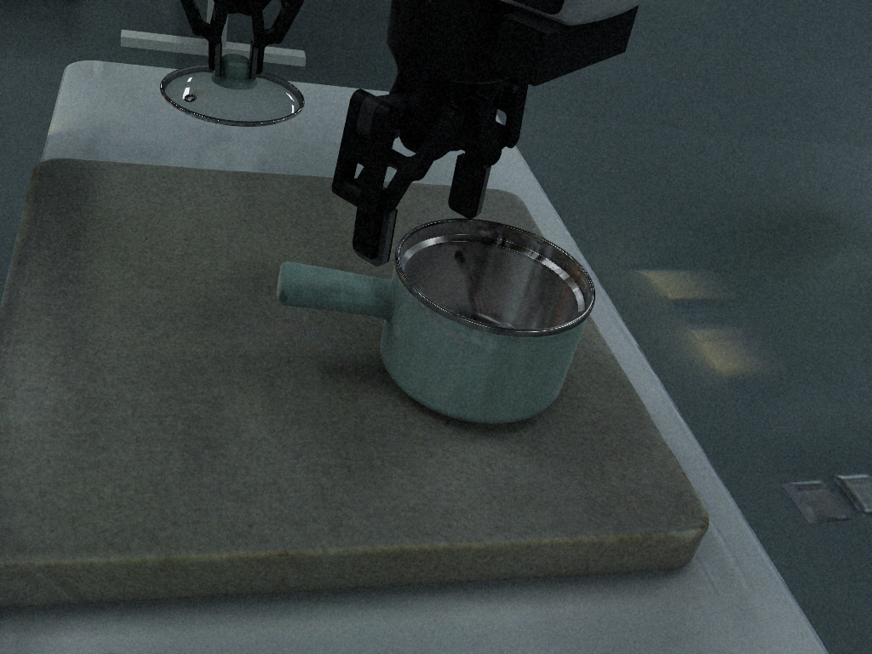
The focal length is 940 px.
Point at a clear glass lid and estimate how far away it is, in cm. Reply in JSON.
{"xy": [194, 95], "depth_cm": 101.3}
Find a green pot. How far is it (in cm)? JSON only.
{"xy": [466, 353], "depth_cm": 68.4}
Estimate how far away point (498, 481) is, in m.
0.687
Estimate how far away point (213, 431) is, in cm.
67.1
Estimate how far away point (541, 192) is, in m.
1.200
